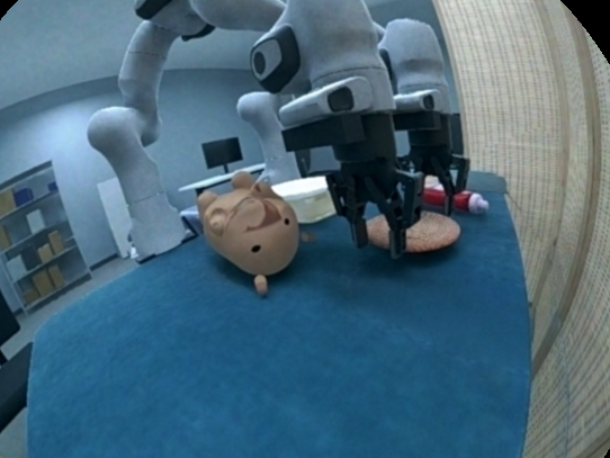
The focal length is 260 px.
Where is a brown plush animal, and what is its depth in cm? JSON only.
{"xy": [245, 238], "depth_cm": 31.5}
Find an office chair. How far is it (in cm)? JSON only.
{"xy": [21, 373], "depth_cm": 54.4}
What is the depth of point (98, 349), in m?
0.270
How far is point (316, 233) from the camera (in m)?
0.500
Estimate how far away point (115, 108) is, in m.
0.421
